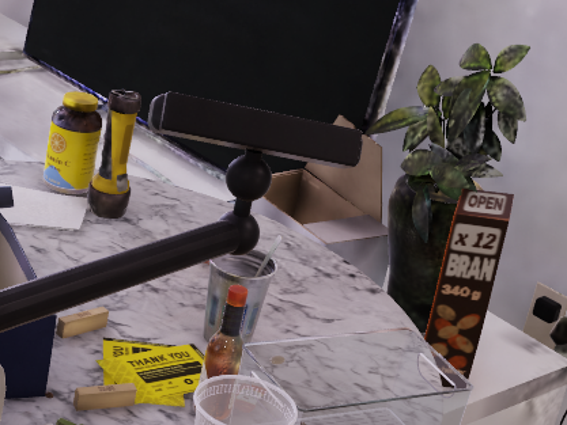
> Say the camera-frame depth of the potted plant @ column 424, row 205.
2.31 meters.
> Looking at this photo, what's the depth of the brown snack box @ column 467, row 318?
2.28 meters.
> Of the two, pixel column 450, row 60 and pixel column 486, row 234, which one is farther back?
Pixel column 450, row 60.
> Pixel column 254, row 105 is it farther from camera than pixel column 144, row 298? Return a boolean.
True
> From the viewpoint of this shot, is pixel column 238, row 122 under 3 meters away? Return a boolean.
True
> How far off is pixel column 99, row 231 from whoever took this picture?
2.27 meters.
